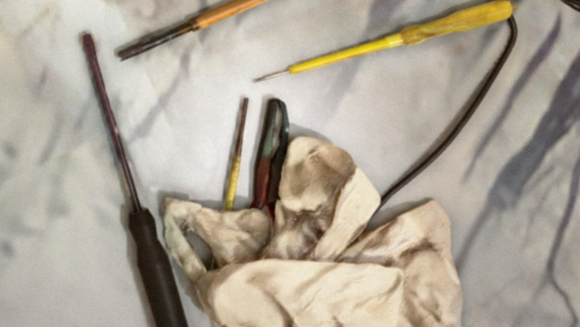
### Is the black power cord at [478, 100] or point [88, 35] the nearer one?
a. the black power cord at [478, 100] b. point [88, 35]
b

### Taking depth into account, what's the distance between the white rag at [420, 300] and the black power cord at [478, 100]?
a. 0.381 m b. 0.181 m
b

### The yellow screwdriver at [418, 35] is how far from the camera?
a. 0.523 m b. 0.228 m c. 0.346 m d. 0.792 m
d

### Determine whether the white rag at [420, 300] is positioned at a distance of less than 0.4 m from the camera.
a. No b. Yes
a

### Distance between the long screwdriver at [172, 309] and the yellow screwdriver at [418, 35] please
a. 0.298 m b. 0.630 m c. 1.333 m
a

